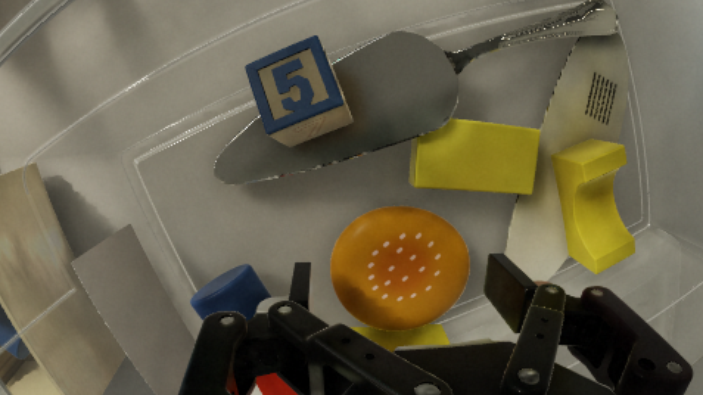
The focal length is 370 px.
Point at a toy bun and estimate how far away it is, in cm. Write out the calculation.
Location: (378, 283)
Endpoints: (330, 268), (469, 268)
Apparent span = 469 - 330 = 139 px
True span ~ 6.8 cm
Distance = focal length * true span / apparent span = 370 * 6.8 / 139 = 18.1 cm
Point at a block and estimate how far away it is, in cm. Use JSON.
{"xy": [313, 99], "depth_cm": 12.5}
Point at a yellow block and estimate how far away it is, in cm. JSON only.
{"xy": [599, 243], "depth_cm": 15.9}
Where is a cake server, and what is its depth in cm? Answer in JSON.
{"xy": [408, 80], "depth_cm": 14.9}
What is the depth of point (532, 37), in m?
0.140
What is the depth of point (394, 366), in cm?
8.3
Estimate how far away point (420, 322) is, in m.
0.182
